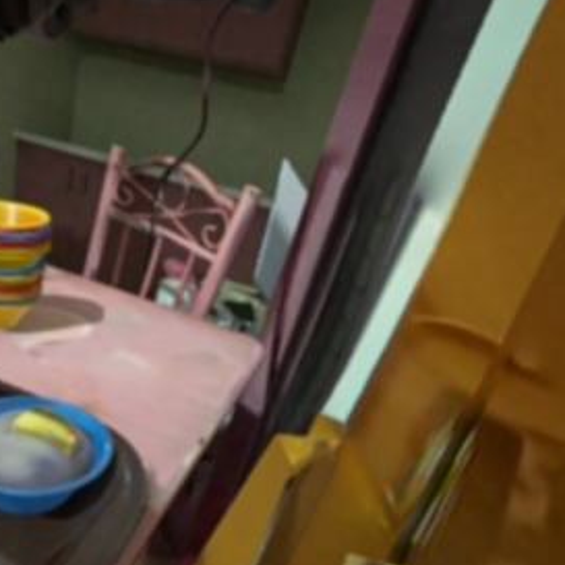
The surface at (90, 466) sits 6.7 inches from the camera.
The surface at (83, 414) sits 7.9 inches from the camera.
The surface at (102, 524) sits 5.6 inches from the camera.
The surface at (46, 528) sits 5.9 inches from the camera.
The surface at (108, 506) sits 6.0 inches from the camera.
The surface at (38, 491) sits 5.4 inches from the camera.
